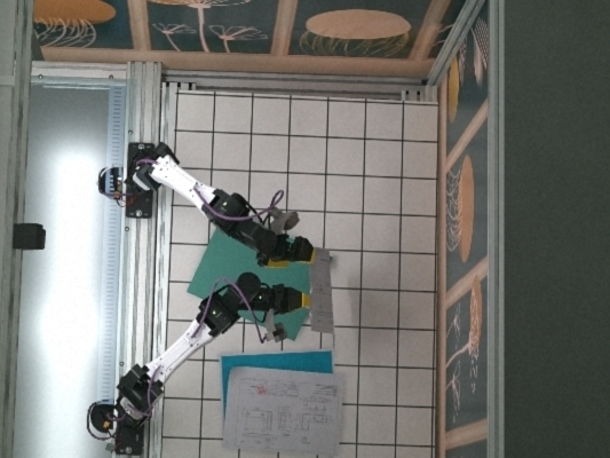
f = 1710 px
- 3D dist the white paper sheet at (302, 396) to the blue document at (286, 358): 0.11 m
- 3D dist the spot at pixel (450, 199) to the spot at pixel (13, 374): 1.37 m
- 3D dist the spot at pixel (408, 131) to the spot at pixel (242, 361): 0.75 m
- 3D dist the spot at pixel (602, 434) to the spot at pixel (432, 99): 1.29 m
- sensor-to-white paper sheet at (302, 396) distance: 4.39 m
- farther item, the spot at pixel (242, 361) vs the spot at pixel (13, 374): the spot at pixel (242, 361)
